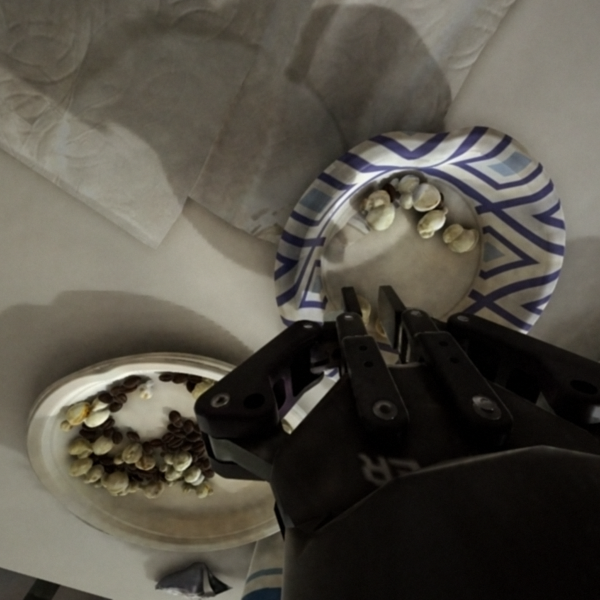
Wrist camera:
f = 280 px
Operator: What is the depth gap between the gripper fingertips and the point at column 96, row 553, along the approach direction only? Report lengths in meters. Leave out the unit.
Robot: 0.015
Operator: For the fingers to point straight at the point at column 247, row 143, how much horizontal and vertical travel is needed? Report lengths in meters. Leave out the unit. Use signs: + is right and down.
Robot: -0.064, -0.085
Operator: How far forward until the jaws are level with the point at column 161, row 348? Report lengths in meters. Leave out the unit.
Robot: 0.017
Operator: Project the fingertip-to-point at column 247, row 143 vector onto the approach axis: how long is it? Report lengths in meters. Leave out the unit.
Robot: 0.013
Operator: Left/right offset of the point at column 96, row 553 with respect to the end effector? Report lengths in meters. Leave out the unit. Count right as positive.
Robot: -0.263
Operator: Operator question: is the point at column 161, row 348 on the right of the gripper?
Robot: no
